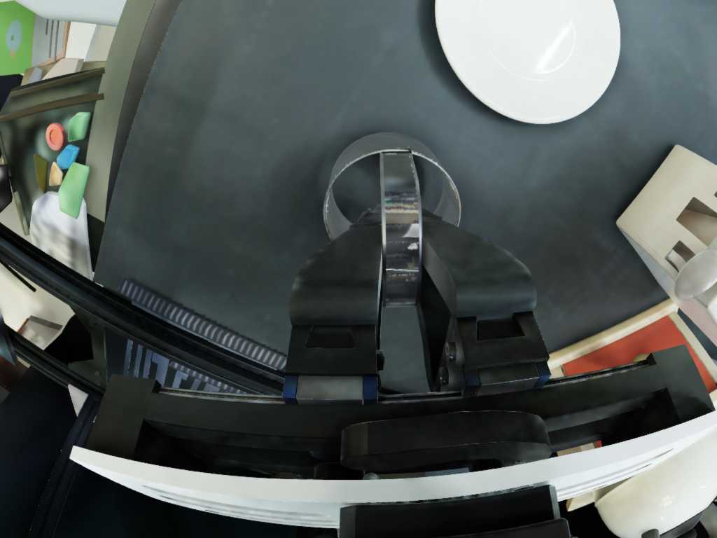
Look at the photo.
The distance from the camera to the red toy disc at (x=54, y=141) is 25.9 cm.
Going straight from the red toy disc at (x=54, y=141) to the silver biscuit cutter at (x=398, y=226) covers 40.6 cm.
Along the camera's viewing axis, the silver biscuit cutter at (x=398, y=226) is 9.8 cm out.
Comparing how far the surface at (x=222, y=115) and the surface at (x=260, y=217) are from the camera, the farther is the surface at (x=260, y=217).
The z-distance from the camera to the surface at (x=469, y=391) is 6.4 cm.
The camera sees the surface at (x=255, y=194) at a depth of 17.8 cm.
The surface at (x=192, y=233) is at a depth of 19.2 cm.
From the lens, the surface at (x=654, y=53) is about 11.8 cm away.
